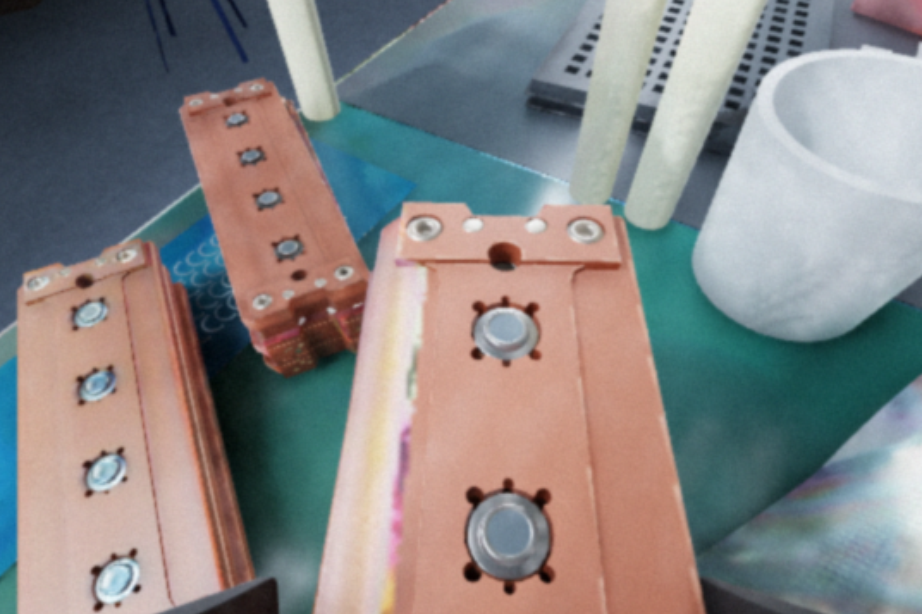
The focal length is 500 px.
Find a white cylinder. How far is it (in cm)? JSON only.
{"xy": [836, 147], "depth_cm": 27.1}
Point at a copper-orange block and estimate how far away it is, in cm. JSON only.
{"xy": [270, 245], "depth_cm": 24.3}
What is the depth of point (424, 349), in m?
0.102
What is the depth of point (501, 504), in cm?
8.2
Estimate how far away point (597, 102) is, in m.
0.270
